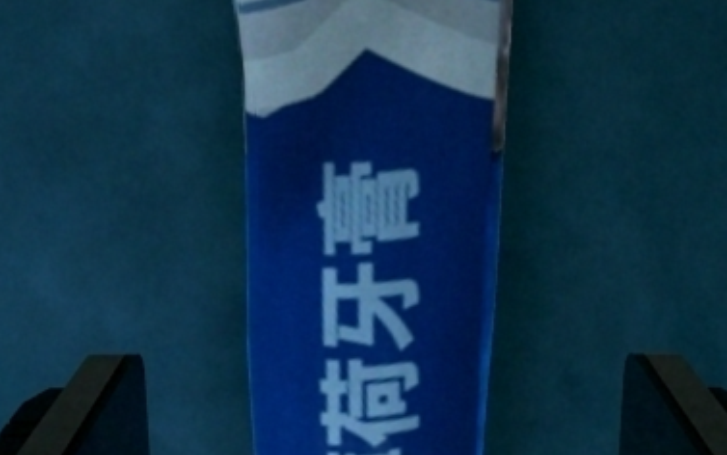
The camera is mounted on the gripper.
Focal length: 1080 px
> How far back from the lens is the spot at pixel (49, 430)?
About 0.125 metres
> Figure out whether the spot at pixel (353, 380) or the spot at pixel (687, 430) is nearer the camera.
The spot at pixel (687, 430)
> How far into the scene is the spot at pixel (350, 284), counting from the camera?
About 0.171 metres
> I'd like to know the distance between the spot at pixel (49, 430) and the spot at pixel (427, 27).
About 0.084 metres
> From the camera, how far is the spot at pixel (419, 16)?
About 0.169 metres
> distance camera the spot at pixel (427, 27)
About 0.169 metres
